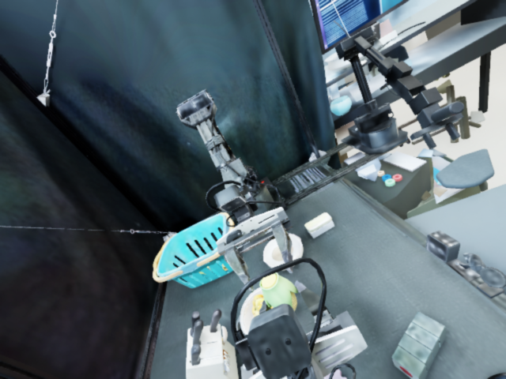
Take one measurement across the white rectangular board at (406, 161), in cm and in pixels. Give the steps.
Actual size ≈ 15.7 cm
Opposite edges: (388, 156), (419, 166)
Apparent size = sqrt((419 - 388)^2 + (166 - 156)^2) = 33 px
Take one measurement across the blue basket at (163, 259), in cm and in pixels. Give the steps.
Actual size ≈ 19.7 cm
Opposite edges: (183, 229), (207, 282)
Apparent size = sqrt((207 - 183)^2 + (282 - 229)^2) = 58 px
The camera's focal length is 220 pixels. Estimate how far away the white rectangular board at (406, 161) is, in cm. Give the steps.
Depth = focal length * actual size / apparent size = 220 * 15.7 / 33 = 104.7 cm
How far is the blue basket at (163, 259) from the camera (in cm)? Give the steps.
Depth = focal length * actual size / apparent size = 220 * 19.7 / 58 = 74.7 cm
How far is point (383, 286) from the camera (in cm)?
46.5
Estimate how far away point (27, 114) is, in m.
0.65
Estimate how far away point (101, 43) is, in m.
0.67
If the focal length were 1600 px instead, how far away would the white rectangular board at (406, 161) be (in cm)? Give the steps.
Depth = focal length * actual size / apparent size = 1600 * 15.7 / 33 = 761.2 cm
